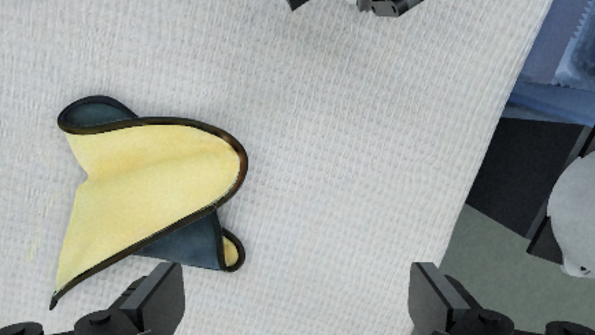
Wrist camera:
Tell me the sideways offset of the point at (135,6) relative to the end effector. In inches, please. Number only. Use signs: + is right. -6
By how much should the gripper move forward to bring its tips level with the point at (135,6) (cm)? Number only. 28
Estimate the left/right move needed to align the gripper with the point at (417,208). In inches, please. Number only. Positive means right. +5
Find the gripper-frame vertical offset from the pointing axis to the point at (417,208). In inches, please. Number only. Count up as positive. -2
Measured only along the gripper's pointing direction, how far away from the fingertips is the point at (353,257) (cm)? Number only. 29
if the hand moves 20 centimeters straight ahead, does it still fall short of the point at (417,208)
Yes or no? Yes.
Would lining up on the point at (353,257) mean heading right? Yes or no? Yes.
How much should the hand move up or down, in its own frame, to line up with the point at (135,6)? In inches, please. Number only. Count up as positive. +6
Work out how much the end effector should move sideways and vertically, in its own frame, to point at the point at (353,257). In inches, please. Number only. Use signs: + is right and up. (+2, -4)
